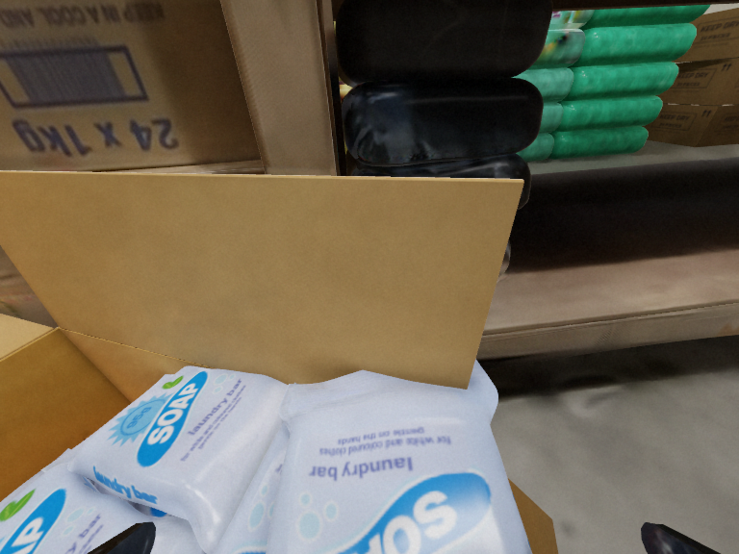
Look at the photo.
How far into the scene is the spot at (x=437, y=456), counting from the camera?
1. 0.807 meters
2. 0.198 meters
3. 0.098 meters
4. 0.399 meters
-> 3
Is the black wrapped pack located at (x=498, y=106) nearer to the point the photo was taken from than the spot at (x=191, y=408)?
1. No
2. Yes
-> 1
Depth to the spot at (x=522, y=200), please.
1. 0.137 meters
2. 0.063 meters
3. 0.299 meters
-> 3
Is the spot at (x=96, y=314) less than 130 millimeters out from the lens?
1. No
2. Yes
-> 1
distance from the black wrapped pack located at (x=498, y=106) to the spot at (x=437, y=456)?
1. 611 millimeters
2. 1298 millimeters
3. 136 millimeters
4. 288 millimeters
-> 4
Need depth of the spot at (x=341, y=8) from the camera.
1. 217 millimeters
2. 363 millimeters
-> 1
